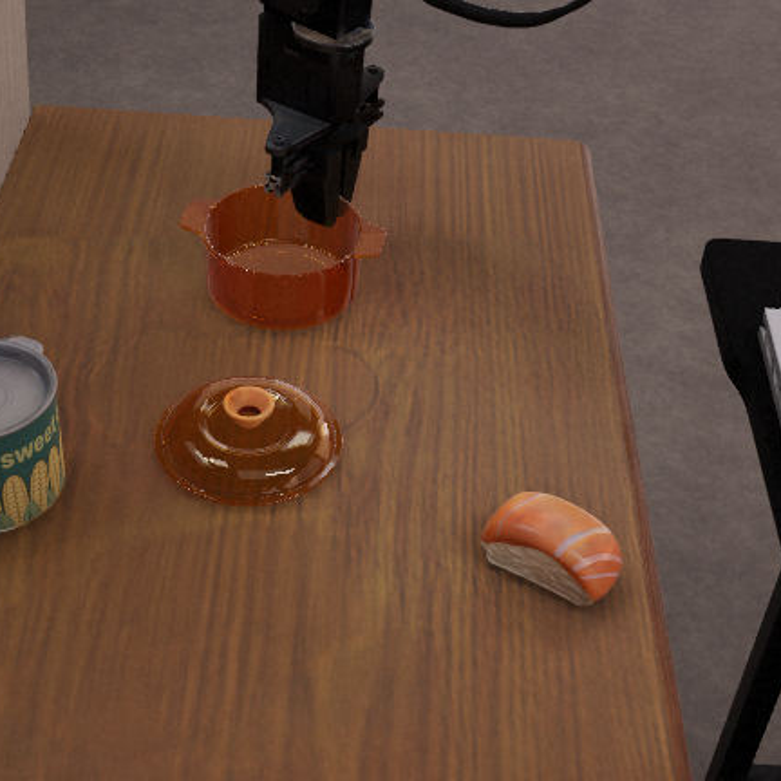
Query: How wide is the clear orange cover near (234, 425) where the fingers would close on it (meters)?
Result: Best guess: 0.088 metres.
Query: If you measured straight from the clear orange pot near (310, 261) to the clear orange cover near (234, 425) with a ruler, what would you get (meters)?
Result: Around 0.153 metres.
